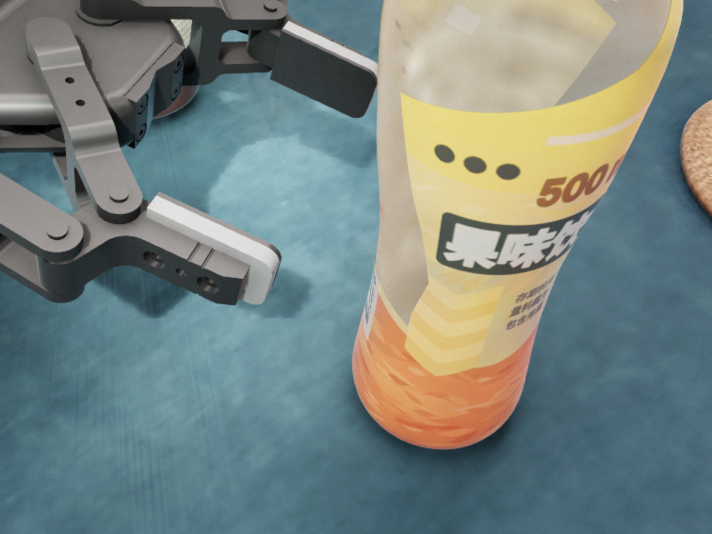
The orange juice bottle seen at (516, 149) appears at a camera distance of 15.6 centimetres.
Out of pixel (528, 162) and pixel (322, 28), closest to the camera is pixel (528, 162).
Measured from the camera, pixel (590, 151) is 15.9 centimetres away.
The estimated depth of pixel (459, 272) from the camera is 19.5 centimetres.
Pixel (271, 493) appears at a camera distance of 25.8 centimetres.
